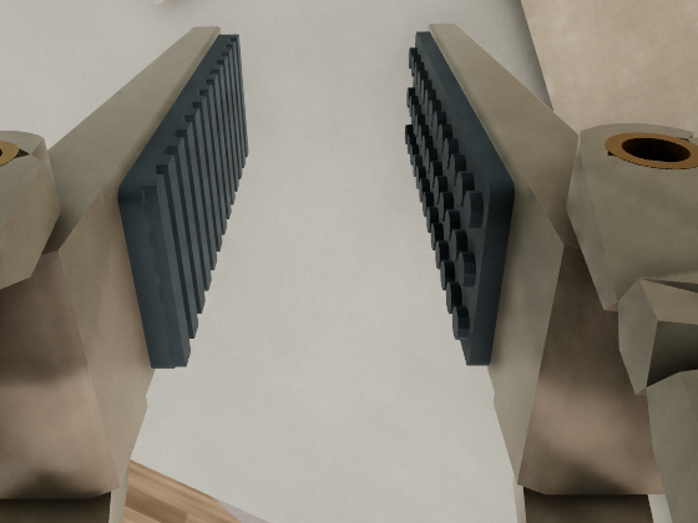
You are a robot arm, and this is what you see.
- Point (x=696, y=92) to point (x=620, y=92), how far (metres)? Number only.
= 0.014
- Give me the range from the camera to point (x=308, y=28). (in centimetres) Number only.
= 14.1
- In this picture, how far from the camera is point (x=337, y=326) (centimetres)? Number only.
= 17.1
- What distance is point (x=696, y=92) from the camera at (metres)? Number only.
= 0.125
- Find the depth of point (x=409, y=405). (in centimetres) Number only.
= 17.5
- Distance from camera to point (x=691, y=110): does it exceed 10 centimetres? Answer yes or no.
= yes
